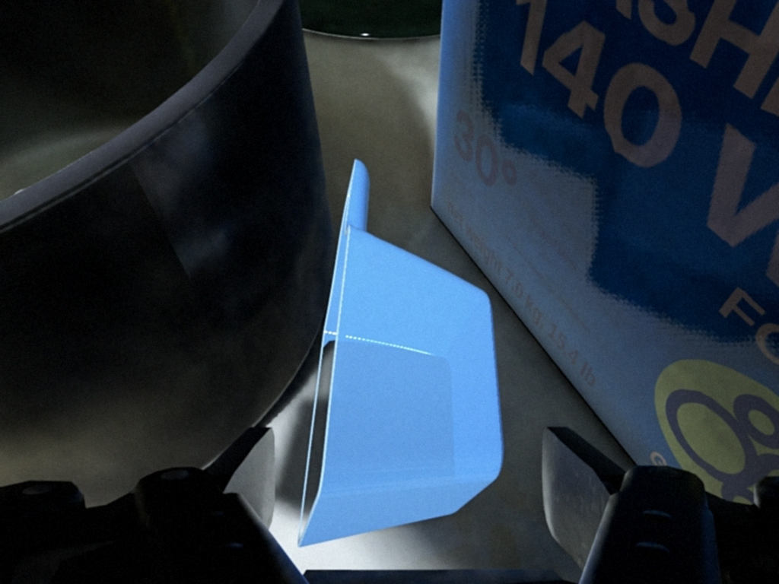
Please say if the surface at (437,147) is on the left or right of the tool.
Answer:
To line up with the surface at (437,147), the gripper must shift right.
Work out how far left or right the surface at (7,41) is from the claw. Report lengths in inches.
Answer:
Taken left-right from the claw, the surface at (7,41) is located 6.2 inches to the left.
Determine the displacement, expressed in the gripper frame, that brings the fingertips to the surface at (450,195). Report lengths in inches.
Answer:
To touch the surface at (450,195), the robot must shift its gripper 0.7 inches to the right, 3.2 inches up and 3.0 inches forward.
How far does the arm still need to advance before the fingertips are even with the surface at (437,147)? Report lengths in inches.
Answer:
In the gripper's forward direction, the gap from the tips to the surface at (437,147) measures 2.8 inches.
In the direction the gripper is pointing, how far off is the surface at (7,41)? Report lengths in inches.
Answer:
Only counting the approach direction, the surface at (7,41) is forward of the fingertip plane by 3.2 inches.
